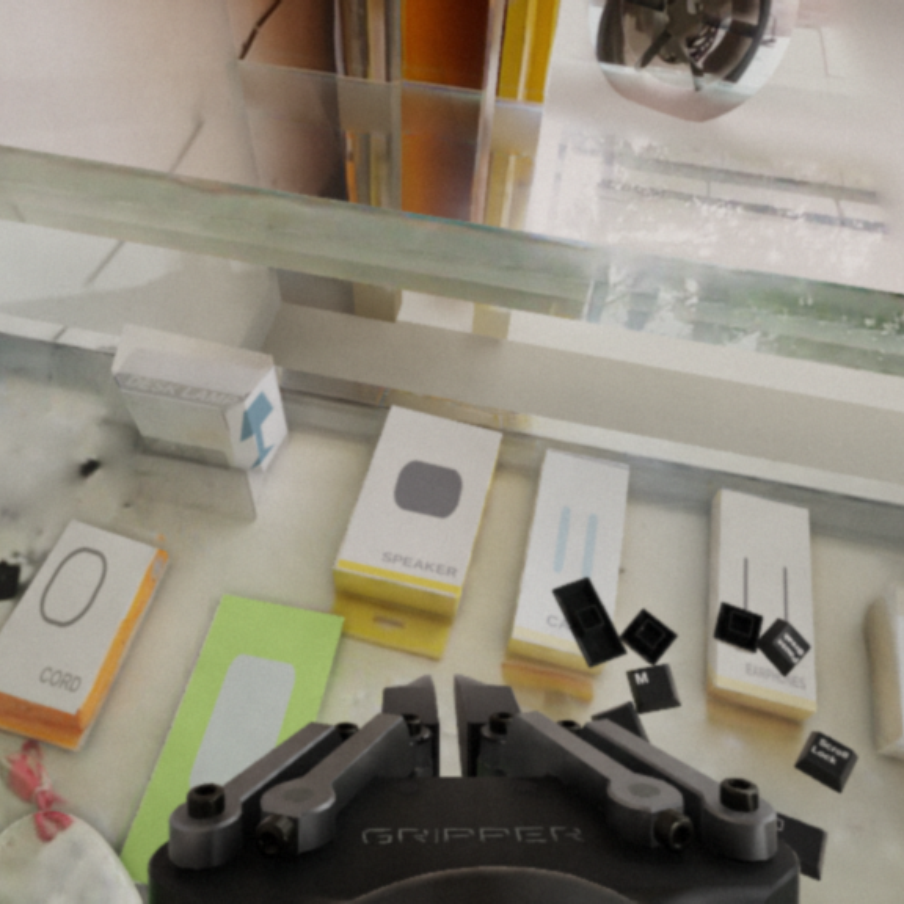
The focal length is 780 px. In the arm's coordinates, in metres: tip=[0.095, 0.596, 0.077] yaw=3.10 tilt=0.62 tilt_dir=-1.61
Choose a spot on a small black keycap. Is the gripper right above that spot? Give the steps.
Small black keycap: pixel (729, 633)
Going straight down, the gripper lands at: (432, 753)
Offset right in the image: about 0.126 m
Offset up in the image: about 0.046 m
Image right, in the arm's axes = (cos(yaw), sin(yaw)) = (cos(3.10), sin(3.10)) = (-0.999, 0.042)
Image up, in the arm's axes = (-sin(yaw), cos(yaw)) = (-0.042, -0.999)
Move = offset right * image right + offset up * image up = 0.126 * (-0.999, 0.042) + 0.046 * (-0.042, -0.999) = (-0.128, -0.041) m
Goal = tip + move = (0.095, 0.596) + (-0.128, -0.041) = (-0.033, 0.555) m
Distance to move = sqrt((-0.128)^2 + (-0.041)^2) = 0.134 m
Lined up (within 0.02 m)? 0.134 >= 0.02, so no
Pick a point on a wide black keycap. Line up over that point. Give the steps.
Wide black keycap: pixel (589, 612)
Going straight down, the gripper lands at: (432, 753)
Offset right in the image: about 0.069 m
Offset up in the image: about 0.056 m
Image right, in the arm's axes = (cos(yaw), sin(yaw)) = (cos(3.10), sin(3.10)) = (-0.999, 0.042)
Image up, in the arm's axes = (-sin(yaw), cos(yaw)) = (-0.042, -0.999)
Move = offset right * image right + offset up * image up = 0.069 * (-0.999, 0.042) + 0.056 * (-0.042, -0.999) = (-0.071, -0.053) m
Goal = tip + move = (0.095, 0.596) + (-0.071, -0.053) = (0.024, 0.543) m
Distance to move = sqrt((-0.071)^2 + (-0.053)^2) = 0.089 m
Lined up already (within 0.02 m)? 0.089 >= 0.02, so no
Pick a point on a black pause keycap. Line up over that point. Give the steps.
Black pause keycap: pixel (779, 636)
Going straight down, the gripper lands at: (432, 753)
Offset right in the image: about 0.146 m
Offset up in the image: about 0.044 m
Image right, in the arm's axes = (cos(yaw), sin(yaw)) = (cos(3.10), sin(3.10)) = (-0.999, 0.042)
Image up, in the arm's axes = (-sin(yaw), cos(yaw)) = (-0.042, -0.999)
Move = offset right * image right + offset up * image up = 0.146 * (-0.999, 0.042) + 0.044 * (-0.042, -0.999) = (-0.148, -0.038) m
Goal = tip + move = (0.095, 0.596) + (-0.148, -0.038) = (-0.053, 0.558) m
Distance to move = sqrt((-0.148)^2 + (-0.038)^2) = 0.153 m
Lined up already (within 0.02 m)? 0.153 >= 0.02, so no
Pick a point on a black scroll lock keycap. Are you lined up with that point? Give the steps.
Black scroll lock keycap: pixel (826, 757)
Going straight down, the gripper lands at: (432, 753)
Offset right in the image: about 0.152 m
Offset up in the image: about -0.004 m
Image right, in the arm's axes = (cos(yaw), sin(yaw)) = (cos(3.10), sin(3.10)) = (-0.999, 0.042)
Image up, in the arm's axes = (-sin(yaw), cos(yaw)) = (-0.042, -0.999)
Move = offset right * image right + offset up * image up = 0.152 * (-0.999, 0.042) + (-0.004) * (-0.042, -0.999) = (-0.152, 0.010) m
Goal = tip + move = (0.095, 0.596) + (-0.152, 0.010) = (-0.057, 0.606) m
Distance to move = sqrt((-0.152)^2 + 0.010^2) = 0.152 m
Lined up (within 0.02 m)? 0.152 >= 0.02, so no
